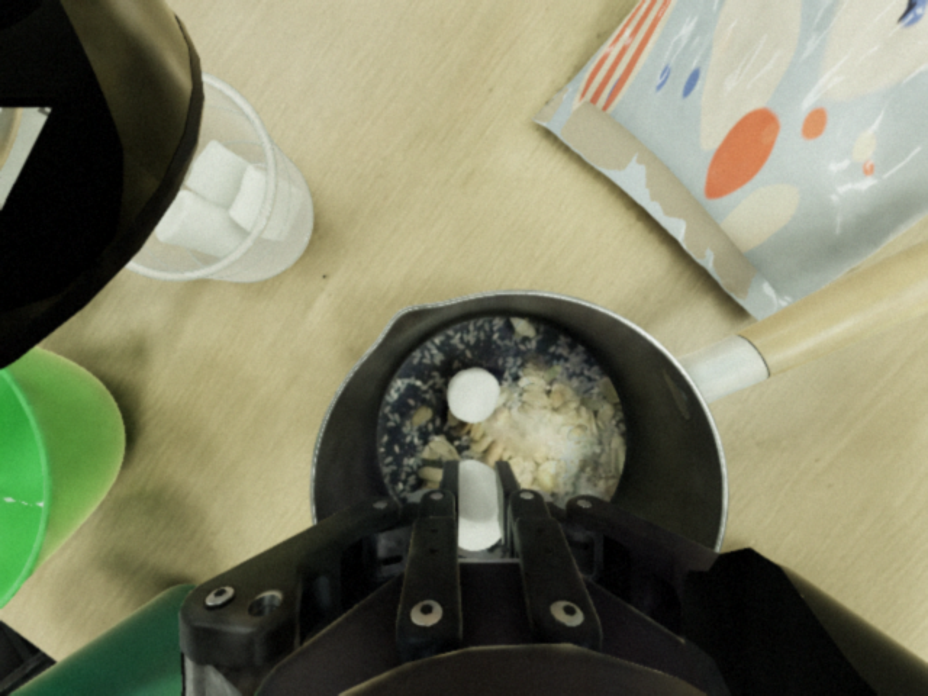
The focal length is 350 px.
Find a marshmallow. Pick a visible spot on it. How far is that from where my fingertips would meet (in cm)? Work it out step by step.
Where the fingertips would meet: at (477, 481), depth ≈ 16.6 cm
Marshmallow: at (469, 406), depth ≈ 17.9 cm
Forward = object depth - fingertip depth = 17.9 - 16.6 = 1.3 cm
Right of the fingertips ≈ -0.3 cm
Down from the fingertips ≈ -3.3 cm
Straight-line distance = sqrt(forward^2 + right^2 + down^2) = sqrt(1.3^2 + (-0.3)^2 + (-3.3)^2) = 3.6 cm
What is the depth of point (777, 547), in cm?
21.6
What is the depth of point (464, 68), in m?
0.21
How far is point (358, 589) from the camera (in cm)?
10.7
